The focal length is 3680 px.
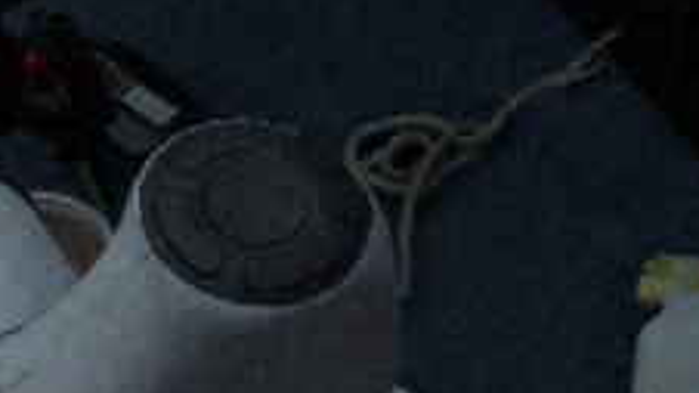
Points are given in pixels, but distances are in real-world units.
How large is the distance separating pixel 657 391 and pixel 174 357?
2.319 feet

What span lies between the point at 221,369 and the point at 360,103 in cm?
84.1

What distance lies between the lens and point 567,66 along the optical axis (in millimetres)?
1926

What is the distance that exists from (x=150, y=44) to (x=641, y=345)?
0.33m

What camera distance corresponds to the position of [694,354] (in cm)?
176.2

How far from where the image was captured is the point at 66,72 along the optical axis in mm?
1723

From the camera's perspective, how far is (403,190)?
187.2 centimetres

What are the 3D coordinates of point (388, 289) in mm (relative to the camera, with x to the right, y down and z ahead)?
(12, 28, 1106)

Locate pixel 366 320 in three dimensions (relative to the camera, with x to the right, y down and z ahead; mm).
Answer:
(5, 37, 1097)

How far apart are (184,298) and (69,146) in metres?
0.66

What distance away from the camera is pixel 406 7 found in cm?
195.2

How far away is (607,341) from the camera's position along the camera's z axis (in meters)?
1.82

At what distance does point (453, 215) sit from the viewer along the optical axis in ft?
6.13

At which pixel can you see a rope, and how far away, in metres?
[354,140], 1.884 metres

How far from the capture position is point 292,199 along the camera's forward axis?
108.9 cm
